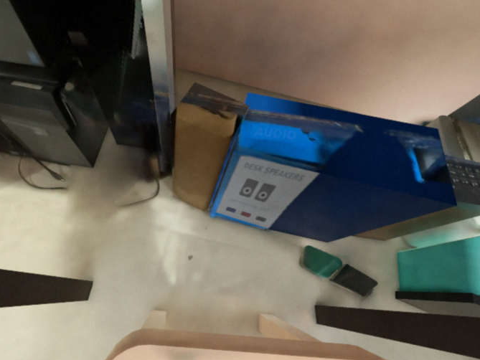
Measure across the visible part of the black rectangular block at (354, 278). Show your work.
Actual span ≈ 6.7 cm
Endpoints: (348, 291), (359, 270)
Span in pixels = √((359 - 348)² + (291 - 270)²) = 24 px
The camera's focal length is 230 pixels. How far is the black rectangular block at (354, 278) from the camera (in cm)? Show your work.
Depth = focal length · actual span / span in pixels = 230 · 6.7 / 24 = 64.2 cm
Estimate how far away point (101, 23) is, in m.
0.420
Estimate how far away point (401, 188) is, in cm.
41.2
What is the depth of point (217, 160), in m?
0.491
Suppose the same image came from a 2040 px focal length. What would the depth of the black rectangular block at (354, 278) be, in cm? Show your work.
Depth = focal length · actual span / span in pixels = 2040 · 6.7 / 24 = 569.5 cm
